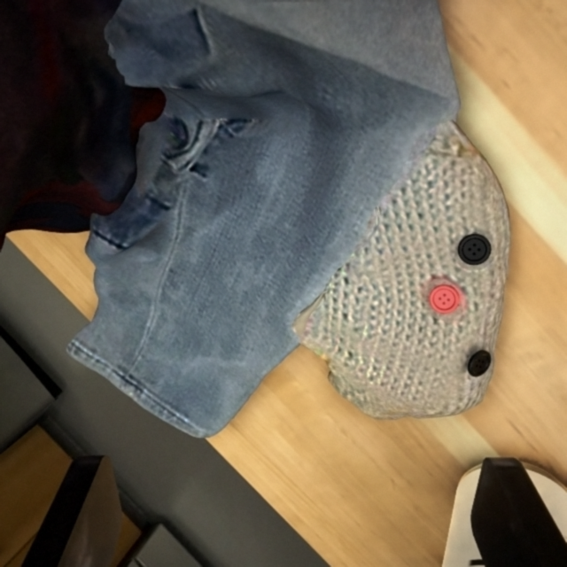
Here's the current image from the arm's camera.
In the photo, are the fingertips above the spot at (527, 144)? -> no
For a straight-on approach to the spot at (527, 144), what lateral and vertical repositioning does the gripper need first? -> right 11.1cm / up 3.8cm
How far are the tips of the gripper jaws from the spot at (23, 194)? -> 16.2cm
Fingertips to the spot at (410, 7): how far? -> 17.9cm
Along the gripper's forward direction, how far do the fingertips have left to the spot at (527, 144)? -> 15.6cm
